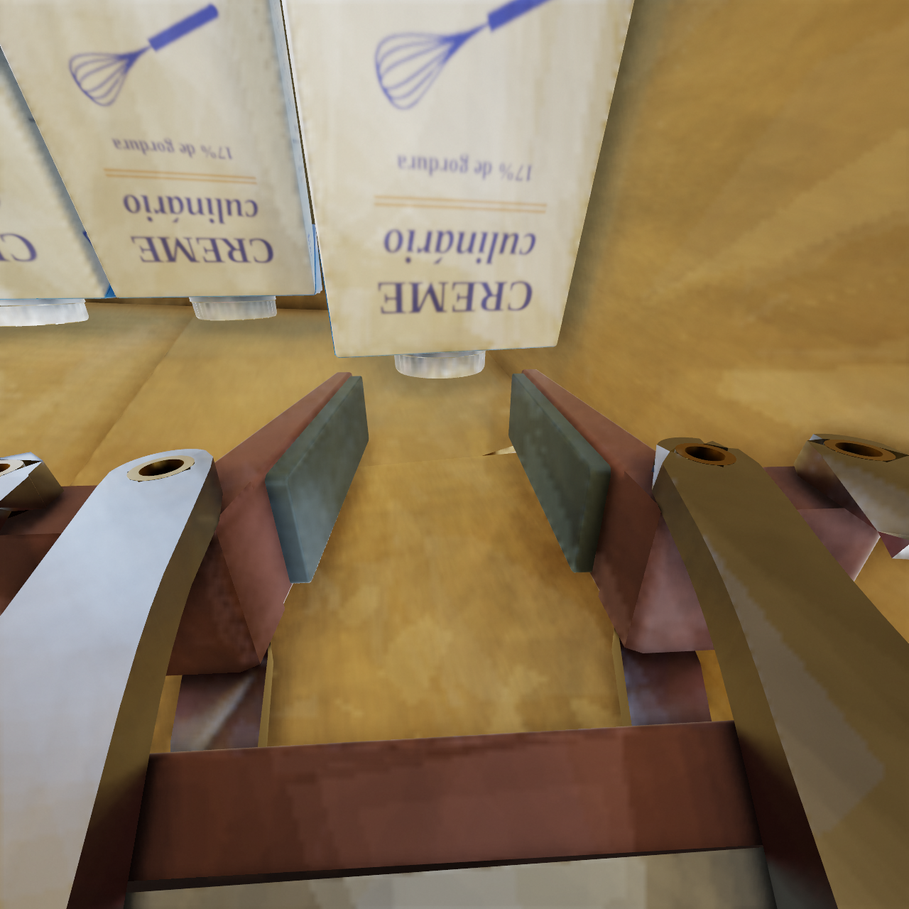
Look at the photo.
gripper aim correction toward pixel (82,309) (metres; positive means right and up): -0.15, 0.02
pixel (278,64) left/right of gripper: left
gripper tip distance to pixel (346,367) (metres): 0.09
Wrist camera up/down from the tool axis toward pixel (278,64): up
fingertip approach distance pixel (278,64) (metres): 0.06
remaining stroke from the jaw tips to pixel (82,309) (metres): 0.08
